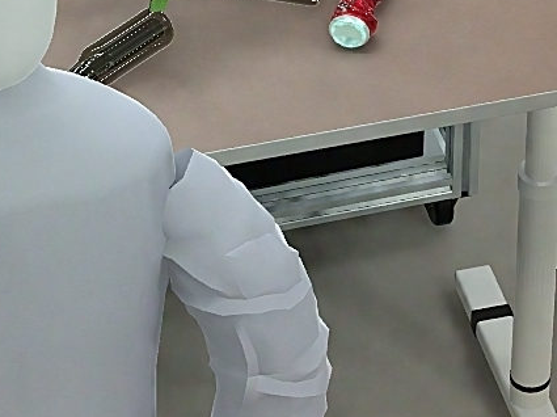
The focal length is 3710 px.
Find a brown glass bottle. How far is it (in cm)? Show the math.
Location: (110, 47)
Opposite edges: (109, 31), (133, 68)
Size in the image = sqrt((133 - 109)^2 + (68 - 31)^2) = 44 px
Actual size ≈ 5.2 cm
Distance = focal length * actual size / size in the image = 3710 * 5.2 / 44 = 438.5 cm
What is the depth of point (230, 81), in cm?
437.0
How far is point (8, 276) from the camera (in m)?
3.403
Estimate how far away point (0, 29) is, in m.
3.216
